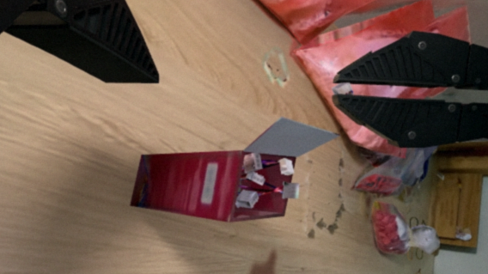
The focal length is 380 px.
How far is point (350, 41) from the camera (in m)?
0.412
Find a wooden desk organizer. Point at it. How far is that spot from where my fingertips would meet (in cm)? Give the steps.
Where the fingertips would meet: at (146, 182), depth ≈ 20.3 cm
Wooden desk organizer: at (462, 173), depth ≈ 76.2 cm
Ahead = object depth - fingertip depth = 76.2 - 20.3 = 55.9 cm
Right of the fingertips ≈ 44.2 cm
Down from the fingertips ≈ -1.7 cm
Distance = √(ahead² + right² + down²) = √(55.9² + 44.2² + (-1.7)²) = 71.3 cm
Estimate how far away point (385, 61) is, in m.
0.222
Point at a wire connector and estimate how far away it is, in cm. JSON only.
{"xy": [288, 170], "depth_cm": 22.5}
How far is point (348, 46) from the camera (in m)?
0.412
